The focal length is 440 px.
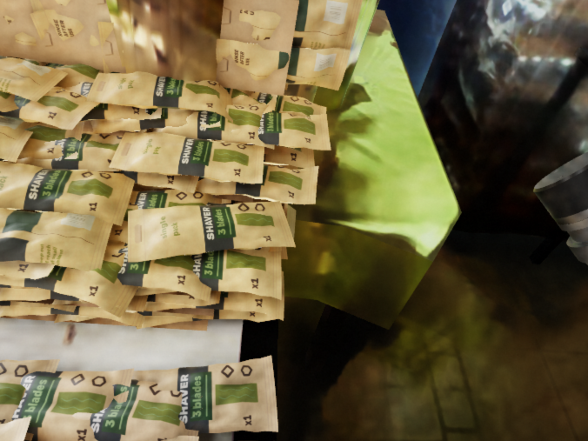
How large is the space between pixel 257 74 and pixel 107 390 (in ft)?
1.190

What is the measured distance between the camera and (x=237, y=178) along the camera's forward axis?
451 millimetres

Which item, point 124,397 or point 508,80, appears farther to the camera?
point 508,80

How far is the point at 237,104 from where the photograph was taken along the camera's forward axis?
0.518 m

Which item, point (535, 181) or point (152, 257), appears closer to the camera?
point (152, 257)

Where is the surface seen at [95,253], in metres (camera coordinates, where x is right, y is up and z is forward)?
(-0.175, -0.029, 0.386)

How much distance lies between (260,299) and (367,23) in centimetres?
49.4

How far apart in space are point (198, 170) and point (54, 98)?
173 millimetres

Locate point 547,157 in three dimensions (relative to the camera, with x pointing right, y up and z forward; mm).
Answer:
(732, 181, 1254)

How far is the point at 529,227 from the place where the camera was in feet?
4.844

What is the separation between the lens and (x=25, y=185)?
1.332ft

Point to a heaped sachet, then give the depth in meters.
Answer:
(23,227), 0.374 meters

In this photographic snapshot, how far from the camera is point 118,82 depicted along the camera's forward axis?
1.558 feet

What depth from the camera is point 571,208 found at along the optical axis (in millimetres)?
317

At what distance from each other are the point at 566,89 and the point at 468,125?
0.914ft

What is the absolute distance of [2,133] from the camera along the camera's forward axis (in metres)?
0.435

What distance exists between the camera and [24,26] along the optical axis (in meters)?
0.470

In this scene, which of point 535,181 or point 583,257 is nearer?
point 583,257
